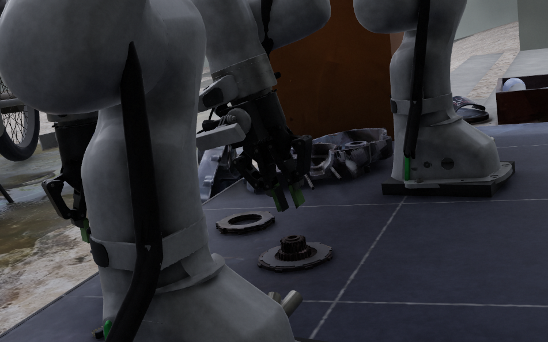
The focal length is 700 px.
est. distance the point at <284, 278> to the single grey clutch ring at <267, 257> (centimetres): 7.9
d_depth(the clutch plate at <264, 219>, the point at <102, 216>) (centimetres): 58.1
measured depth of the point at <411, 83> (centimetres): 125.3
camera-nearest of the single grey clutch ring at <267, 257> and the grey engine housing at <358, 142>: single grey clutch ring
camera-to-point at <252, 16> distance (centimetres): 101.4
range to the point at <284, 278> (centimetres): 97.1
